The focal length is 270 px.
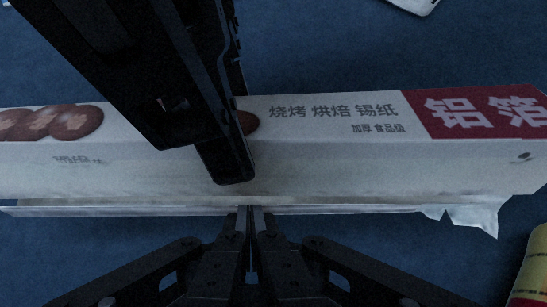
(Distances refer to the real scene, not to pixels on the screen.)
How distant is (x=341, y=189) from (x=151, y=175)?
0.347 ft

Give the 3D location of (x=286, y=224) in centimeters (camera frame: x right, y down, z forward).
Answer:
(0.9, 6.2, 22.3)

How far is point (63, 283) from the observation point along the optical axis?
0.183 m

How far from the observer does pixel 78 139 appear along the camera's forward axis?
0.122 metres

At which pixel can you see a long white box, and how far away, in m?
[316, 169], 0.142 m

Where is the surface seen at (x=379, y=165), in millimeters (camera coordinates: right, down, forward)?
(50, 8, 143)

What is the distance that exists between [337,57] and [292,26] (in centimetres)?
6.2

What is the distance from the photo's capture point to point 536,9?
34.5cm

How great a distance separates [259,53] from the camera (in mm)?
300

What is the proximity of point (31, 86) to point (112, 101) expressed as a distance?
30.4 centimetres

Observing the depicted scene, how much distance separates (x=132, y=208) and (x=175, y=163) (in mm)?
45

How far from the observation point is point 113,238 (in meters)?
0.203

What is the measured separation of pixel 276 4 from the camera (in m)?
0.333

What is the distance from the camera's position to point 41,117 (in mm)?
135

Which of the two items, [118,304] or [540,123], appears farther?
[540,123]

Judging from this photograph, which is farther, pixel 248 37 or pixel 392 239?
pixel 248 37

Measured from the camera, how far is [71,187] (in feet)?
0.457

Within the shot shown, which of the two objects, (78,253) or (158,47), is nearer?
(158,47)
